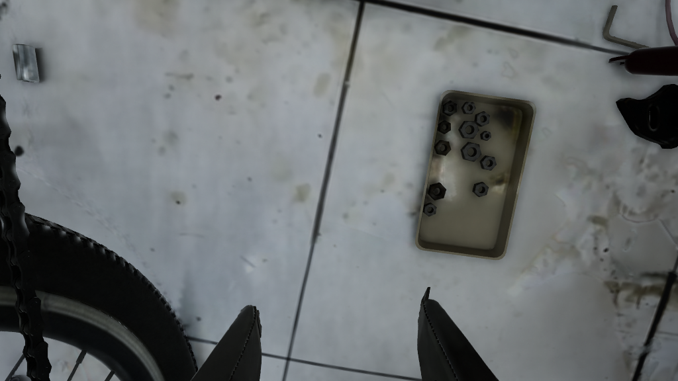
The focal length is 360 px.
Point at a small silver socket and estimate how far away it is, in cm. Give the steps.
Position in the image: (23, 59)
Edge pixels: (22, 44), (28, 81)
Size in pixels = sqrt((28 - 22)^2 + (81 - 44)^2) = 37 px
Physical size: about 3.6 cm
Distance from the camera = focal length * physical size / size in pixels = 360 * 3.6 / 37 = 35.0 cm
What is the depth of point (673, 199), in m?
0.396
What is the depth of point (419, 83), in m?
0.380
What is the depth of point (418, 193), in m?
0.397
